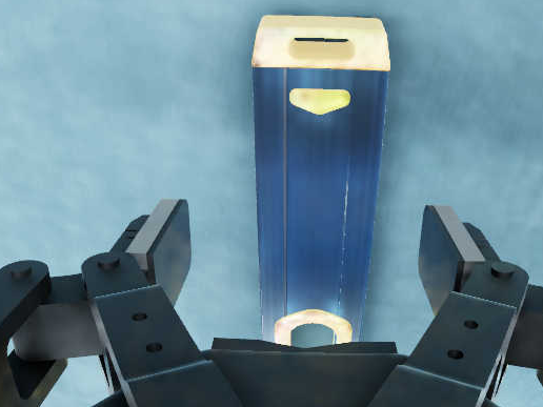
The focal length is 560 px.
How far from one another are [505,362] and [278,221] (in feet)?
0.421

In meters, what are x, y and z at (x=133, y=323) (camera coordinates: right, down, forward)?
(-0.022, 0.019, 0.085)

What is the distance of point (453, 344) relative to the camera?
0.079 meters

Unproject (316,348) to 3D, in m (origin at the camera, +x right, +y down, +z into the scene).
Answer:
(0.007, 0.024, 0.091)

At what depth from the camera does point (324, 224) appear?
225 mm

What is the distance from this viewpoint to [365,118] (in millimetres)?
197

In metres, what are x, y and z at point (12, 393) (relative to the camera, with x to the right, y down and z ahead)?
(-0.049, 0.036, 0.094)

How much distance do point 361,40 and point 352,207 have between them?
68 mm

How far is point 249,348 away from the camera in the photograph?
0.091 meters

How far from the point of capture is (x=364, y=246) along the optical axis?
230mm

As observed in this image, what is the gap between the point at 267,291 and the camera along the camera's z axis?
0.812 feet

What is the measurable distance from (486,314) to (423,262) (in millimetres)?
65

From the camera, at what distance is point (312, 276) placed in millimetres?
241

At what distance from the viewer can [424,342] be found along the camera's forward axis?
8.0cm

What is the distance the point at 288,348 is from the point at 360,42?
0.125 meters

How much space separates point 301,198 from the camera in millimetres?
219
